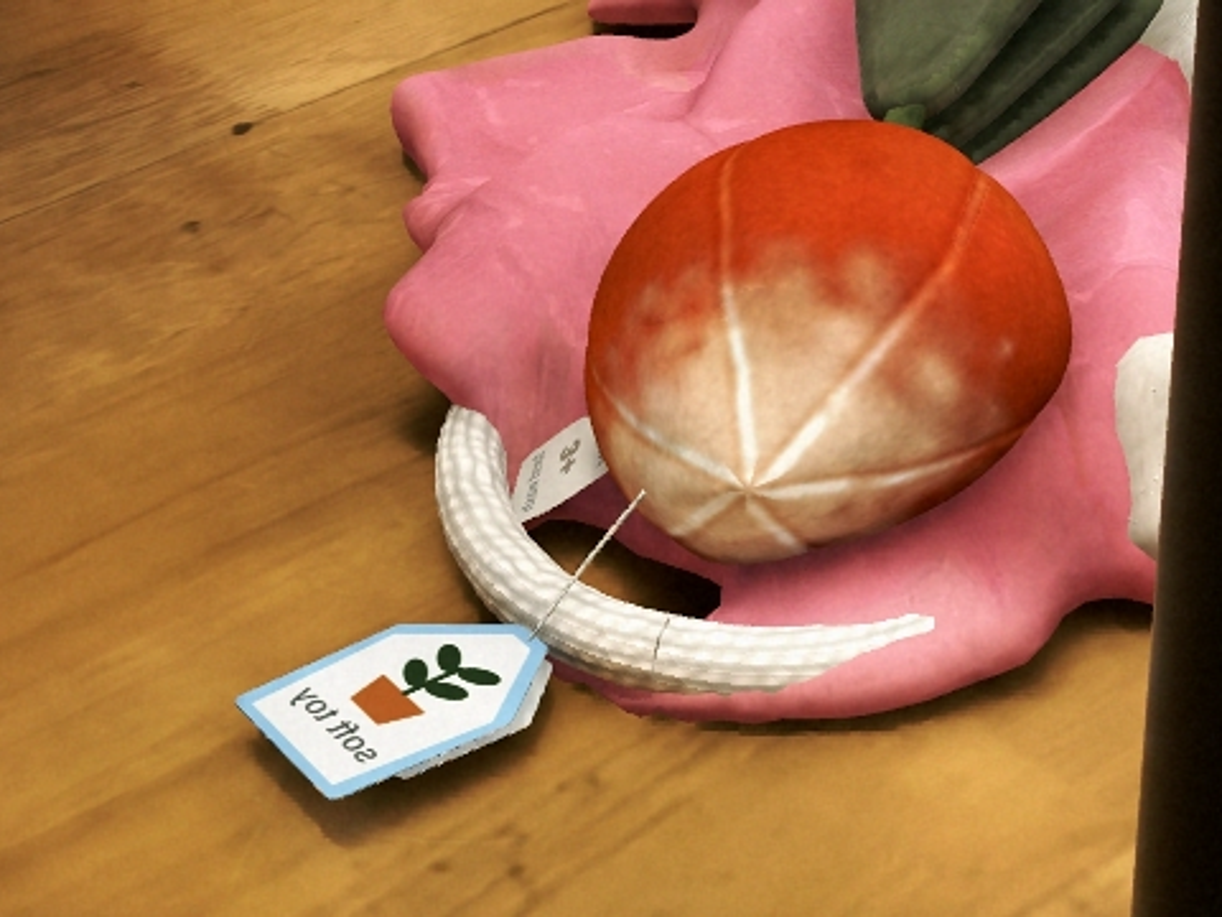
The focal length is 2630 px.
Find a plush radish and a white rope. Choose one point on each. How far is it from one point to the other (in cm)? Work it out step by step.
Plush radish: at (828, 375), depth ≈ 41.4 cm
White rope: at (721, 668), depth ≈ 42.2 cm
Offset across the image ≈ 5.0 cm
Depth offset = 42.2 - 41.4 = 0.8 cm
Distance = sqrt(offset across the image^2 + depth offset^2) = sqrt(5.0^2 + 0.8^2) = 5.1 cm
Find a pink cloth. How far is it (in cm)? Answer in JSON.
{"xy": [1116, 205], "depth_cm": 46.4}
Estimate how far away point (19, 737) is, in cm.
43.4
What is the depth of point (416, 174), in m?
0.59
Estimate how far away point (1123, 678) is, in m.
0.43
